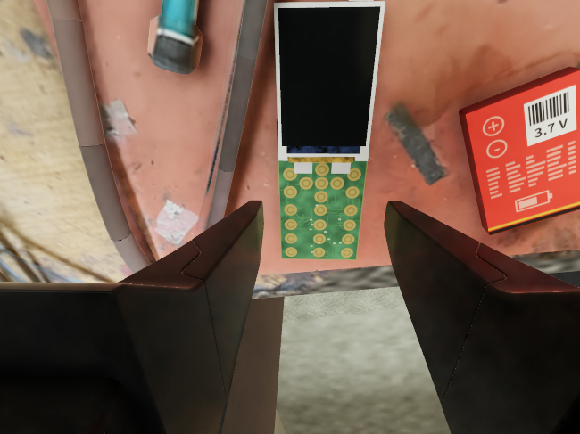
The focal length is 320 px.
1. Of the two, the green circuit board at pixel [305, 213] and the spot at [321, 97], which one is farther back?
The green circuit board at pixel [305, 213] sits farther back.
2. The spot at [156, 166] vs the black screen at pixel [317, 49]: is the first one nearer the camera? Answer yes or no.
no
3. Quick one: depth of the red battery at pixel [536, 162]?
111 millimetres.
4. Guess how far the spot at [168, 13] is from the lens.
The depth is 87 millimetres.
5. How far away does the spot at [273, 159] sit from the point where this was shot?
Its depth is about 121 millimetres.
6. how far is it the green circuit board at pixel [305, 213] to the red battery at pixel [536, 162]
approx 83 millimetres
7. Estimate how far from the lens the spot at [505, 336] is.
Estimated at 54 millimetres.
